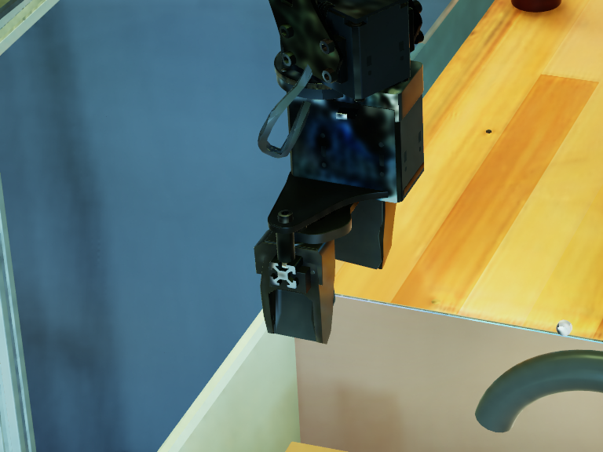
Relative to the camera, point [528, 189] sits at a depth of 1111 mm.
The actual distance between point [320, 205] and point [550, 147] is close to 261 mm.
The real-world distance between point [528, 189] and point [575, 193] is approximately 22 mm.
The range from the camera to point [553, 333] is 1009 mm.
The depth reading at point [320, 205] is 910 mm.
